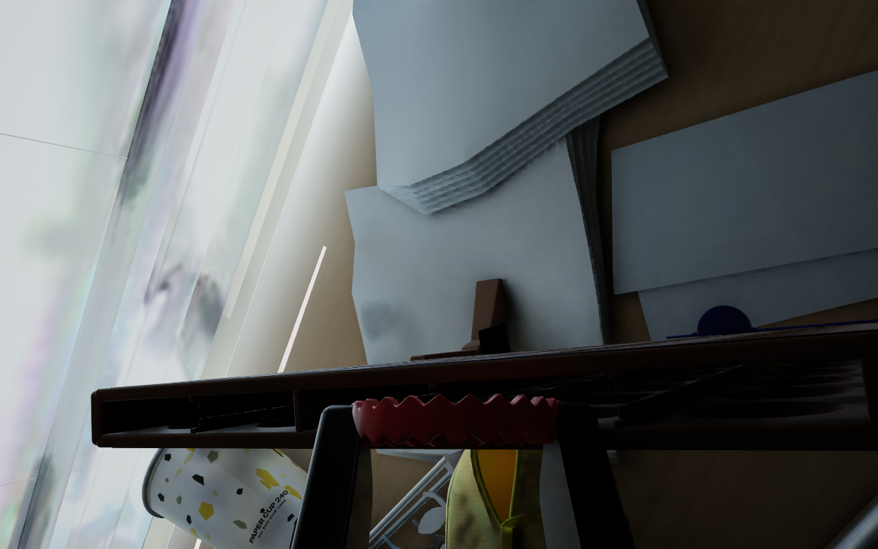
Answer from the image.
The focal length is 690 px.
| fingertip plane to the napkin holder at pixel (431, 523) (centimeters) | 17.4 |
| vertical end effector jog to the napkin holder at pixel (431, 523) in wrist frame (centimeters) | down by 22.4 |
